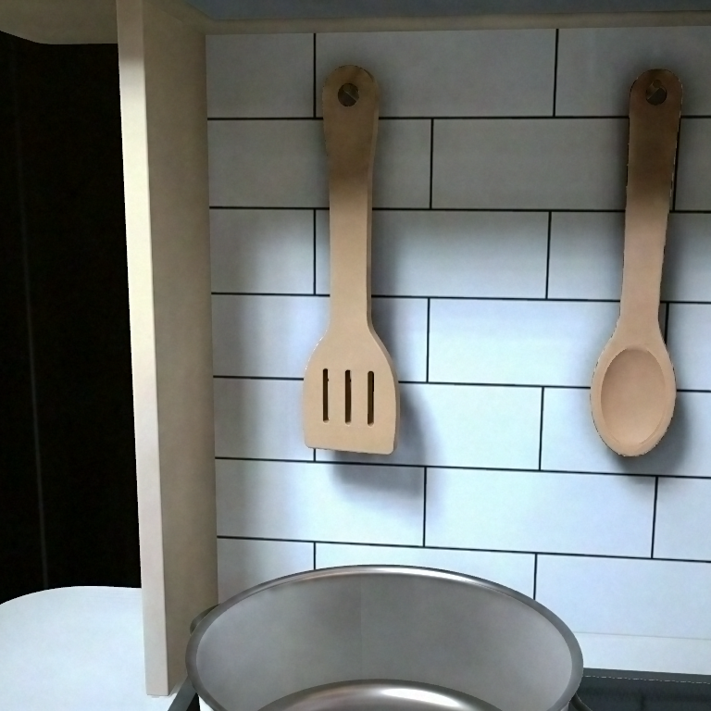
Compute the depth of the wooden spoon near (641,389) in camera coordinates. Give it in mm. Tell me briefly.
Answer:
379 millimeters or so.
how about the wooden spatula near (349,302), is it farther than 200 millimeters from the camera
Answer:
yes
Estimate the distance between the camera and the spot at (647,28). Give it in mm. Tell me briefly.
Answer:
Close to 371 millimeters.
If you stretched a string from the wooden spatula near (349,302) straight to the wooden spoon near (641,389), how long would it be in mm? Tell me briefly.
Answer:
Approximately 122 millimeters.
How far are the spot at (567,585) and the spot at (638,461) from each other in mm? Tell me briefly.
Answer:
About 63 millimeters.
Tell me the distance from the viewpoint to the spot at (445,32). Give it in mm. Tell me briefly.
Answer:
Approximately 381 millimeters.
